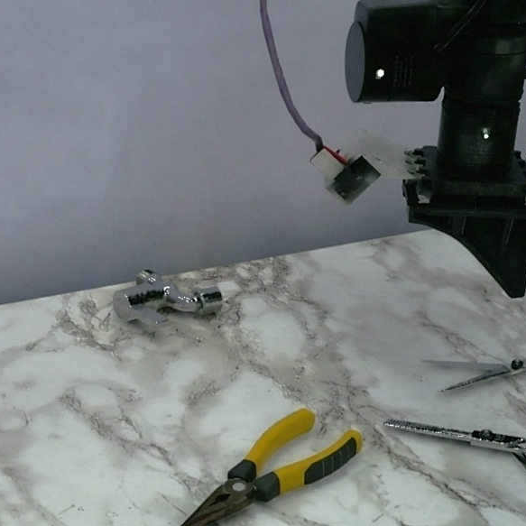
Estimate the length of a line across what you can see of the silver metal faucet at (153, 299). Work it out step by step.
Real size: about 7.9 cm
Edges: (116, 290), (207, 313)
Size in the image = sqrt((207 - 116)^2 + (313 - 290)^2) = 94 px
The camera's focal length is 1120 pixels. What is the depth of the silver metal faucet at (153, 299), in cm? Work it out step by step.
Depth = focal length * real size / size in the image = 1120 * 7.9 / 94 = 94.1 cm
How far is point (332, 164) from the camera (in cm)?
82.1
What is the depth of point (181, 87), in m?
1.001
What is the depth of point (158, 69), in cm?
98.6
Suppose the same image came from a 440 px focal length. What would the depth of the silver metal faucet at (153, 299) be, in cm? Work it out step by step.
Depth = focal length * real size / size in the image = 440 * 7.9 / 94 = 37.0 cm
